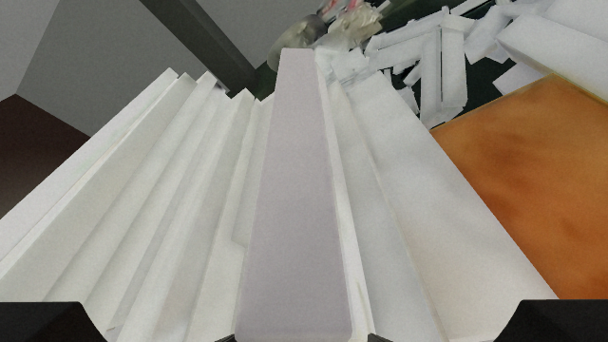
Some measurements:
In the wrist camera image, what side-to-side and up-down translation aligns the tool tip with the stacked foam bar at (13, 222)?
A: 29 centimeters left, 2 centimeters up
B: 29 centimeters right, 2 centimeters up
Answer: A
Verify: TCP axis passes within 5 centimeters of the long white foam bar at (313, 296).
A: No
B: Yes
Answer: B
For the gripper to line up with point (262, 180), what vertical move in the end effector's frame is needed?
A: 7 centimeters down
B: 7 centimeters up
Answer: B
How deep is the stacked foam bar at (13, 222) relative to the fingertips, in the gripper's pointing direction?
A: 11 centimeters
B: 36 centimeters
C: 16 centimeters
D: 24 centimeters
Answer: A
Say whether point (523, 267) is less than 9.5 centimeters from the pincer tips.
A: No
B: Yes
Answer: A
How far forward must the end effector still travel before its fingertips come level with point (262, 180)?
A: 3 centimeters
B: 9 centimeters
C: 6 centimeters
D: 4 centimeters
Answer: B
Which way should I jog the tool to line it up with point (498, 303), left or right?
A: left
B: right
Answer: B
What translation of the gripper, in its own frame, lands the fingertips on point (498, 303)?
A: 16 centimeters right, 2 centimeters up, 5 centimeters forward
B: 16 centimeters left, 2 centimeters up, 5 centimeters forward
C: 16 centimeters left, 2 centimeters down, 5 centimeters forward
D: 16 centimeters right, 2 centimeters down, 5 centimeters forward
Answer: D
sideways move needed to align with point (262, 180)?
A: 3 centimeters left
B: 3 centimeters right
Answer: A
